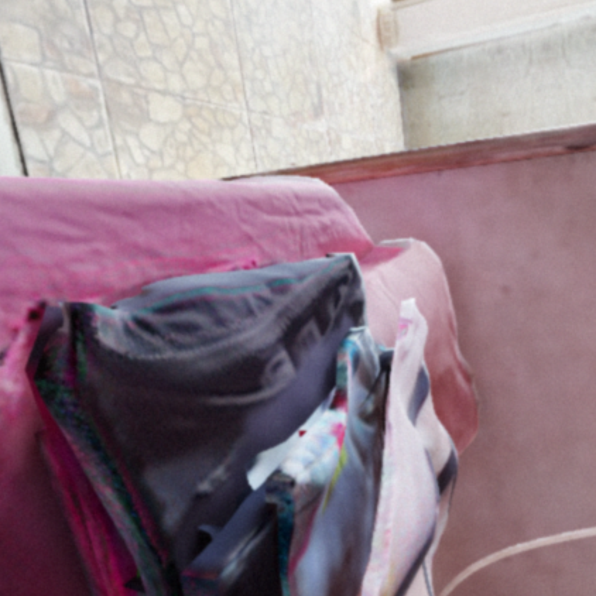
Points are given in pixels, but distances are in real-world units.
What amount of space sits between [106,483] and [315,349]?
0.360ft

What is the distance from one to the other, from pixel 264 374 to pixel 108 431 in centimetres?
6.8

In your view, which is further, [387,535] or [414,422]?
[414,422]

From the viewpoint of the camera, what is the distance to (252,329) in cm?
21.5

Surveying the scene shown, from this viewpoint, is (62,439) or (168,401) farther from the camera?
(62,439)

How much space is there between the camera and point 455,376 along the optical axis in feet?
1.418

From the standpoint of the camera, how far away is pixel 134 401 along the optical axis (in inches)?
6.34

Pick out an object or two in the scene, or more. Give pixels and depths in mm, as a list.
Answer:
- folded clothes [204,390]: 180 mm

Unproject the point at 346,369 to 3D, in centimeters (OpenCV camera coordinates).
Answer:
(3.1, 3.4, 22.5)

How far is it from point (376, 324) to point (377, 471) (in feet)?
0.351

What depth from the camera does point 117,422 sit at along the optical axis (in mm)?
157

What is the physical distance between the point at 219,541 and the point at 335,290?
0.145m

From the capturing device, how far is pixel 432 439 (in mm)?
273

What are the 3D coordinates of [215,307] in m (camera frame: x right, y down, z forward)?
(-0.029, 0.002, 0.210)

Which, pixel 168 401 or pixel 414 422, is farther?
pixel 414 422

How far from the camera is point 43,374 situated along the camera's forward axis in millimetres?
162

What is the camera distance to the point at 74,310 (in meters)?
0.163

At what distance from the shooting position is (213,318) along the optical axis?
0.206 meters
